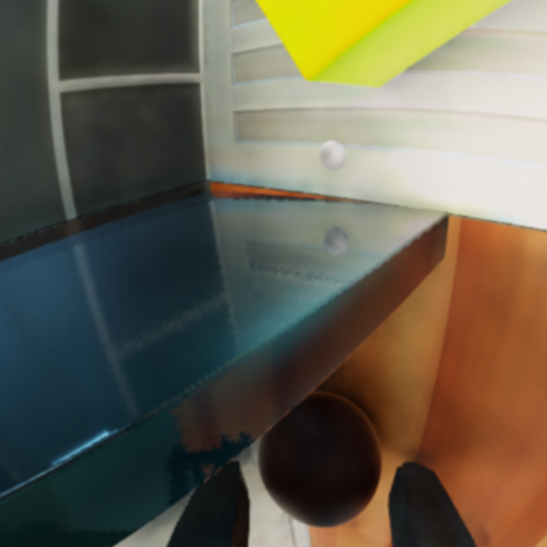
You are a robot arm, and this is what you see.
camera depth of the dark red egg at (296, 471) (inches) ... 3.5
camera range to the point at (489, 343) (inches) ... 3.1
camera range to the point at (505, 442) (inches) ... 3.3
